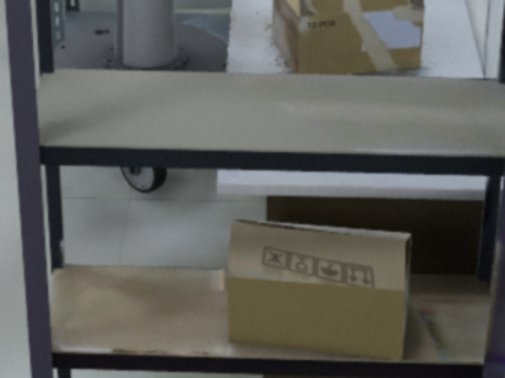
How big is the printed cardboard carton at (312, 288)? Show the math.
Real span ≈ 34.1 cm
Opposite edges: (227, 281), (408, 296)
Span in pixels = √((408 - 227)² + (296 - 281)²) = 182 px
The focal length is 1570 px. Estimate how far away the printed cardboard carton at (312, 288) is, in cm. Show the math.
Depth = focal length · real span / span in pixels = 1570 · 34.1 / 182 = 294.2 cm
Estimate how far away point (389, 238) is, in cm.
299.5
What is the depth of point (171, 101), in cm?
293.9
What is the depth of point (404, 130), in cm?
284.0
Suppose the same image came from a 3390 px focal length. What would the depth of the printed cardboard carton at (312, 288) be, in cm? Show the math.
Depth = focal length · real span / span in pixels = 3390 · 34.1 / 182 = 635.2 cm
